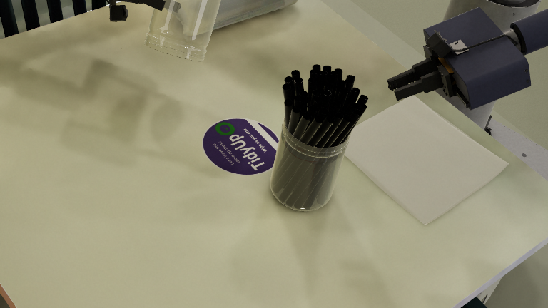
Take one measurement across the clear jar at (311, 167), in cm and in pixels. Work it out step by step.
Physical size ~ 9.2 cm
Edges: (274, 159), (338, 173)
Apparent size = sqrt((338 - 274)**2 + (173 - 159)**2) = 66 px
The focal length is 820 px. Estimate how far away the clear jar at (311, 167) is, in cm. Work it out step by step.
Distance = focal length * physical size / apparent size = 820 * 9.2 / 66 = 114.3 cm
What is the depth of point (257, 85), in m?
1.366
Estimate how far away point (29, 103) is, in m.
1.252
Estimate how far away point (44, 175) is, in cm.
115.5
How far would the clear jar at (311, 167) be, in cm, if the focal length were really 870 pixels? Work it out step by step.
Distance = focal length * physical size / apparent size = 870 * 9.2 / 66 = 121.3 cm
